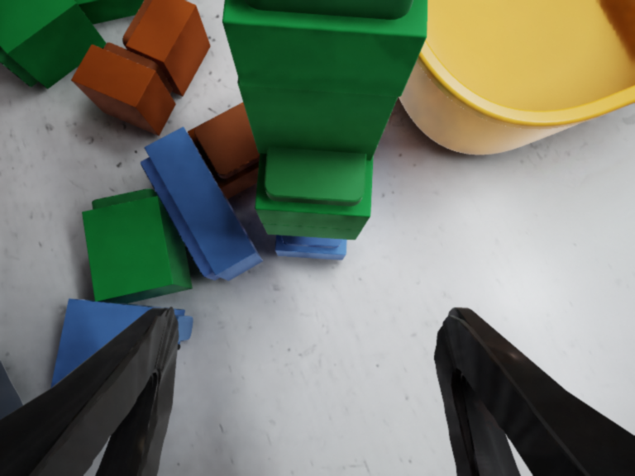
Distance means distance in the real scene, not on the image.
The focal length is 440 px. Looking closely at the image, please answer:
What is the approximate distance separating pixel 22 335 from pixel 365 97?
20.1 cm

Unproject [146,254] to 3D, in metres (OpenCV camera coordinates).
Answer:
(-0.070, 0.007, 0.181)

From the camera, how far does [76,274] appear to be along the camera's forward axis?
0.690 feet

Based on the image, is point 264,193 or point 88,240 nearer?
point 264,193

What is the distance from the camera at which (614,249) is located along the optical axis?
8.61 inches

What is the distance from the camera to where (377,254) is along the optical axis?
216mm

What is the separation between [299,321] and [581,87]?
189mm

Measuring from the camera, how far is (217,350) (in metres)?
0.206

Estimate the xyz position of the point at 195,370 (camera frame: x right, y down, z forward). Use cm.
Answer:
(-5.6, 6.1, 20.4)

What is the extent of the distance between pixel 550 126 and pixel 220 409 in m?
0.180

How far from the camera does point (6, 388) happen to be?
18.7 centimetres

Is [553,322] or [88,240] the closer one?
[88,240]

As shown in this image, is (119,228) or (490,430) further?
(119,228)

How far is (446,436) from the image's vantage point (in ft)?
0.663

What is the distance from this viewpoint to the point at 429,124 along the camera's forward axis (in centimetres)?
20.5

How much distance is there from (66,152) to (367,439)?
20.1cm

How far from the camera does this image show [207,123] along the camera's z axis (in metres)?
0.199
